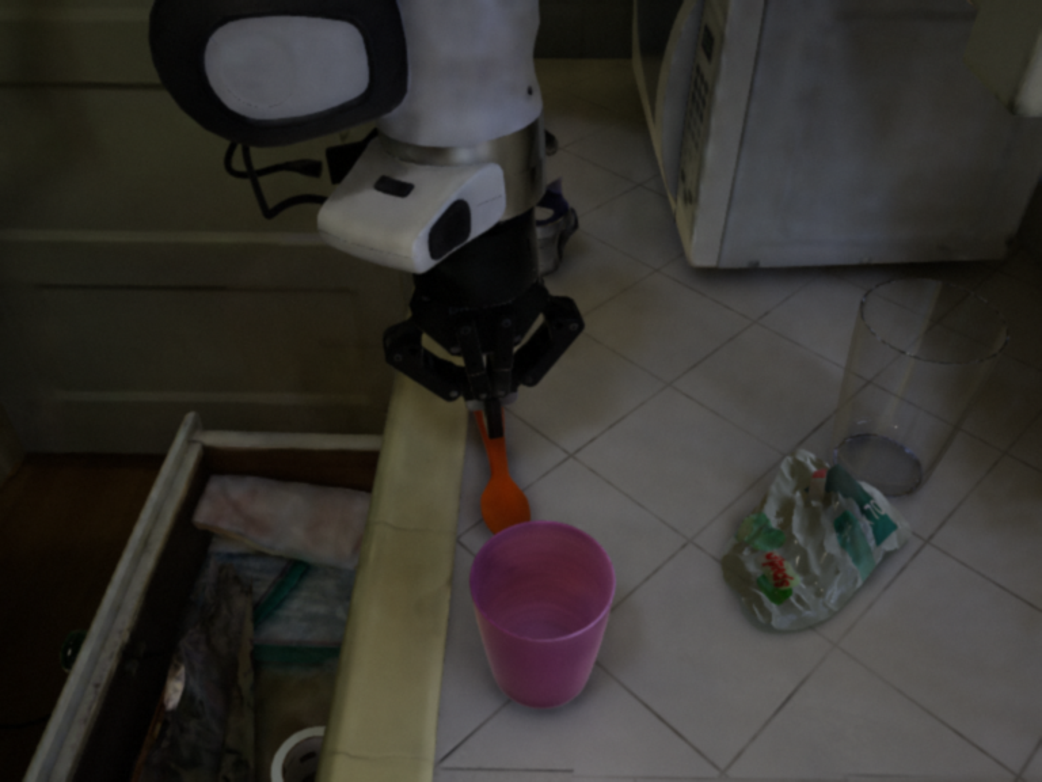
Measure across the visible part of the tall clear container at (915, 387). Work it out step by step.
Actual span ≈ 8.0 cm
Endpoints: (848, 351), (967, 416)
Span in the image = √((967 − 848)² + (416 − 351)²) = 136 px
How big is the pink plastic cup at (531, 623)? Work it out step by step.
Actual span ≈ 10.0 cm
Endpoints: (513, 700), (557, 522)
Span in the image = √((557 − 513)² + (700 − 522)²) = 183 px
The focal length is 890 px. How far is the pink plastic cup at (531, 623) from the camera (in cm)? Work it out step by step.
Depth = focal length × actual span / span in the image = 890 × 10.0 / 183 = 48.6 cm
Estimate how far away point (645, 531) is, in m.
0.58
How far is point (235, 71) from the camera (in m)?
0.38
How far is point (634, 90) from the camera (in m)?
1.10
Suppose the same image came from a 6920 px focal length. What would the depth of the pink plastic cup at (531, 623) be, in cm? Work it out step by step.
Depth = focal length × actual span / span in the image = 6920 × 10.0 / 183 = 378.1 cm
